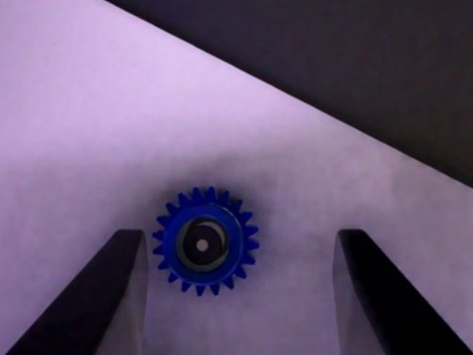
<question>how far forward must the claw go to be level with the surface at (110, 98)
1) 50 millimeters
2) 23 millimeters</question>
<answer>1)</answer>
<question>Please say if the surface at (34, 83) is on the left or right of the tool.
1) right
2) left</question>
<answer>2)</answer>
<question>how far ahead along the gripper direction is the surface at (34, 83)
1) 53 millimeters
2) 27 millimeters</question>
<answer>1)</answer>
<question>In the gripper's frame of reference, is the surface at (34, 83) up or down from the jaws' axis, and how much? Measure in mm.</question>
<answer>2 millimeters up.</answer>
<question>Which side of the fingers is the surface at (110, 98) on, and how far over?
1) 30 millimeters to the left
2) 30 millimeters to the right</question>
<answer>1)</answer>
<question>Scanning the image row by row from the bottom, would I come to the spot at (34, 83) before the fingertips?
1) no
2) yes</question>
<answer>1)</answer>
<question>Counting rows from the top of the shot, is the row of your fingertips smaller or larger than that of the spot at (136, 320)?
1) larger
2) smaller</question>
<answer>2)</answer>
